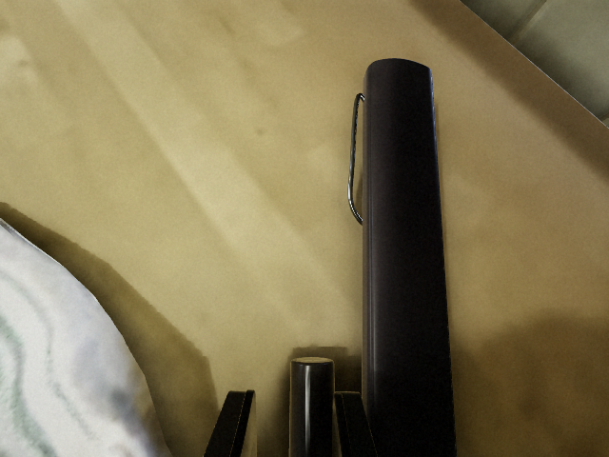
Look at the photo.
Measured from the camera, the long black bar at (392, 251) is 4 inches away.
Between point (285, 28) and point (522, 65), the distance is 5 inches.
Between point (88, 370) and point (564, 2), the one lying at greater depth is point (564, 2).
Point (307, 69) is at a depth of 5 inches.
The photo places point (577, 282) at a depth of 5 inches.
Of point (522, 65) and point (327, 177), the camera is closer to point (327, 177).
